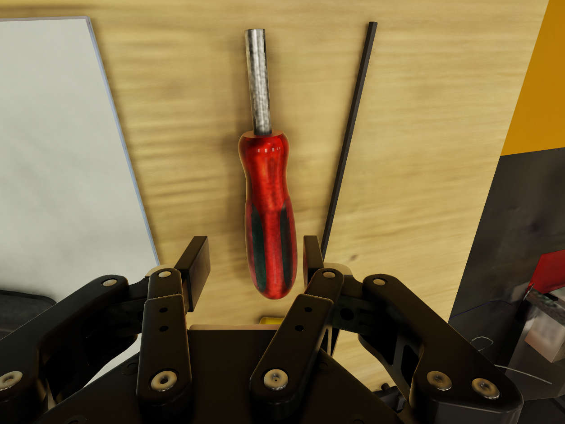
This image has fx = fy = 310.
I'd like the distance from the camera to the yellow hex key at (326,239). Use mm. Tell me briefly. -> 229 millimetres from the camera.
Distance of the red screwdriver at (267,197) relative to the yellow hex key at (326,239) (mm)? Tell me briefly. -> roughly 71 millimetres
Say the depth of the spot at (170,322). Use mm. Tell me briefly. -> 89 millimetres.
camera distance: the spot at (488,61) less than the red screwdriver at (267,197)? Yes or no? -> no
